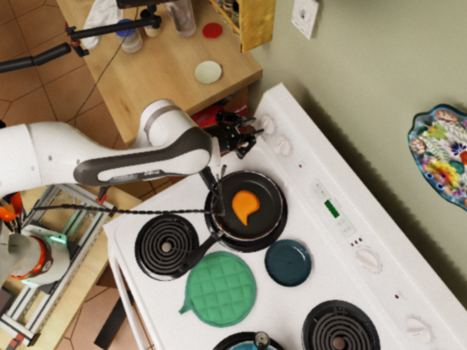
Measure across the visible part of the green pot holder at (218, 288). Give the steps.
Physical size ≈ 19.6 cm
Endpoints: (187, 278), (255, 300)
Apparent size = √((255 − 187)² + (300 − 278)²) = 71 px
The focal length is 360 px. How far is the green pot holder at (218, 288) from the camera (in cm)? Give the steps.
Distance = focal length × physical size / apparent size = 360 × 19.6 / 71 = 99.4 cm
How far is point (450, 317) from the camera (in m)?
0.69
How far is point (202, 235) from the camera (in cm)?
104.8
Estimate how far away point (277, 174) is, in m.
1.10
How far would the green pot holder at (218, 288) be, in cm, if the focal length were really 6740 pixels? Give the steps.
Distance = focal length × physical size / apparent size = 6740 × 19.6 / 71 = 1860.6 cm
